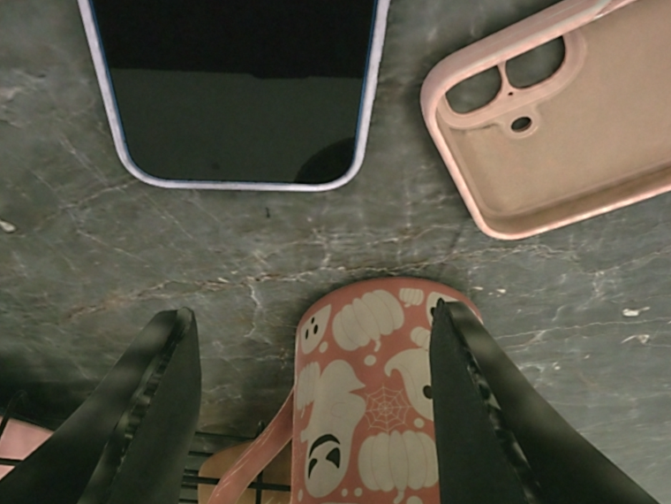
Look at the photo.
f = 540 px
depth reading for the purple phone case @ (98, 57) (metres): 0.138
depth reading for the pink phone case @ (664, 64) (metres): 0.157
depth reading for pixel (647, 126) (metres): 0.173
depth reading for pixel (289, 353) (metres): 0.271
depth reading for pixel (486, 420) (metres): 0.071
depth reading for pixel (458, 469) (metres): 0.082
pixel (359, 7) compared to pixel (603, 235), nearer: pixel (359, 7)
